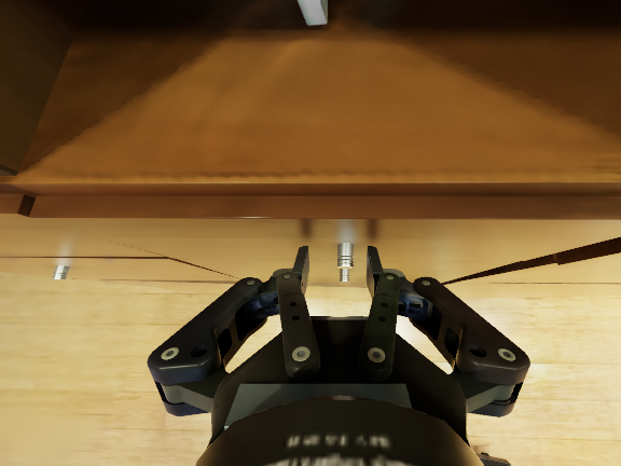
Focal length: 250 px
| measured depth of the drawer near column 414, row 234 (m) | 0.152 |
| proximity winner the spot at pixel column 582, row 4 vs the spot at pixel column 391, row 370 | spot at pixel column 391, row 370 |
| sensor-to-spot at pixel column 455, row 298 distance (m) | 0.112 |
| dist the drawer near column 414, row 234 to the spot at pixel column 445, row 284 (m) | 0.397 |
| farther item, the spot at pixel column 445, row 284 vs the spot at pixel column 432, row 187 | spot at pixel column 445, row 284 |
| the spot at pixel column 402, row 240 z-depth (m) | 0.166 |
